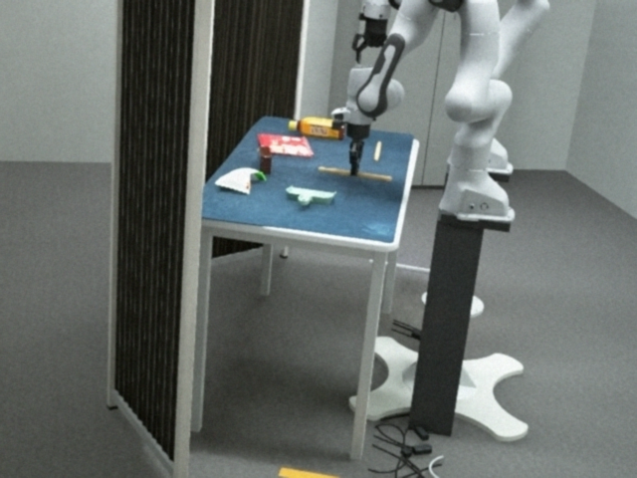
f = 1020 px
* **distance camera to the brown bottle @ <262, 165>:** 10.6 ft.
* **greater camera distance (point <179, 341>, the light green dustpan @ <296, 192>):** The light green dustpan @ <296, 192>.
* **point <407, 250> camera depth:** 15.6 ft.
